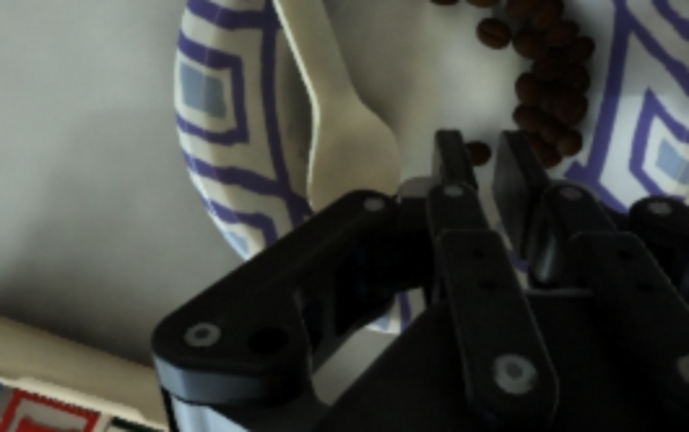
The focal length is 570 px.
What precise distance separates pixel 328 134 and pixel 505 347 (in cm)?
10.4

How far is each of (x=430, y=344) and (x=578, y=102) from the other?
0.12m

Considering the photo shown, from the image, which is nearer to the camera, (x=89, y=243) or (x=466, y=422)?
(x=466, y=422)

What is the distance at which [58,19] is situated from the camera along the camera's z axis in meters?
0.18

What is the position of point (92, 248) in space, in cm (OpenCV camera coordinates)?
(-9.3, 1.2, 22.4)

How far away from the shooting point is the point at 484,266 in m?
0.09

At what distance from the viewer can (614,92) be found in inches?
6.66

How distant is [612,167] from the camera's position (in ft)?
0.57

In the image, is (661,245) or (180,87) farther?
(180,87)

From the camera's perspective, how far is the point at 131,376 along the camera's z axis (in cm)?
23.7

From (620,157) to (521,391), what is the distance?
12.6 centimetres

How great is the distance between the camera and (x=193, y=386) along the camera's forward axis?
3.36 inches

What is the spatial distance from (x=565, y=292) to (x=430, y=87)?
101 millimetres

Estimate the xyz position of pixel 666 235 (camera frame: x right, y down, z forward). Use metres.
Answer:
(0.068, 0.004, 0.113)

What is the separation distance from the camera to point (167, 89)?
0.622 feet

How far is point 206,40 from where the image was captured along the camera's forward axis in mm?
144

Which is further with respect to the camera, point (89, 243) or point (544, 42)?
point (89, 243)
